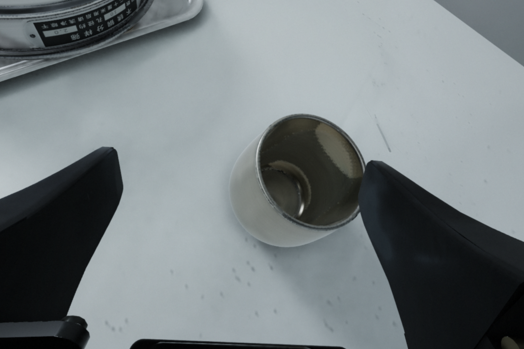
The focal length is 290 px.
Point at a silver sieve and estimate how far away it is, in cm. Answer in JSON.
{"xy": [85, 15], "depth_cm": 20.1}
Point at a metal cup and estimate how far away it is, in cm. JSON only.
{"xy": [316, 171], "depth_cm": 21.3}
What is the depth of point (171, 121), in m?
0.231
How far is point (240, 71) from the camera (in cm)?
26.9
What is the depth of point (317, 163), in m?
0.208
